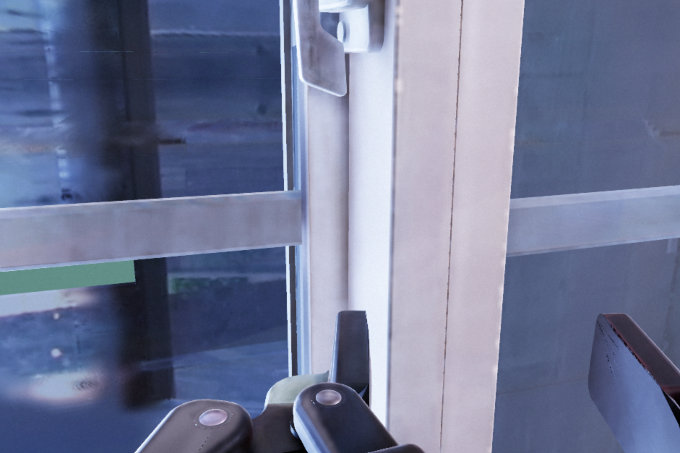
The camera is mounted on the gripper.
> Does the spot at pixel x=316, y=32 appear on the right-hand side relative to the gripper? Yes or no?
No.
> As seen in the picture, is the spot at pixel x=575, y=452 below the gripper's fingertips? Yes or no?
Yes.
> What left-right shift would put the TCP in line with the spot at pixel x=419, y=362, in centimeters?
Left: 1.3 centimeters.
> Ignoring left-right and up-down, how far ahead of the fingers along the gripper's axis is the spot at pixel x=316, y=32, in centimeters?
1.3 centimeters.
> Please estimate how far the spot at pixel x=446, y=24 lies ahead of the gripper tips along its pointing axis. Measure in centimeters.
0.9 centimeters.
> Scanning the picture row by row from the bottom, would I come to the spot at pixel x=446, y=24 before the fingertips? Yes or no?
No.
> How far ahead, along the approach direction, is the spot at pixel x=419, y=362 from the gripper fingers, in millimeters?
6 millimeters.
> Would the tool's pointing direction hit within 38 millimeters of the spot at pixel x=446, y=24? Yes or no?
No.
